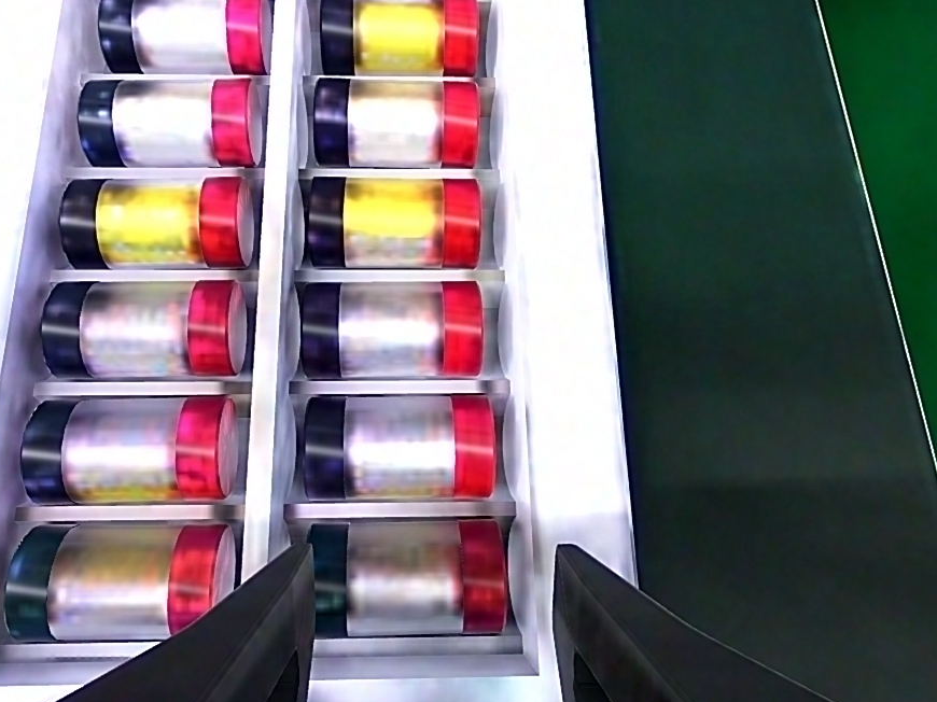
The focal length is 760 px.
L/R of the spot at pixel <7, 621> w.r.t. gripper:
left
sideways and up-down gripper shift to the spot at pixel <907, 260>:
6.3 inches right; 0.4 inches up
the spot at pixel <907, 260> along-axis offset from the jaw tips:
5.8 inches
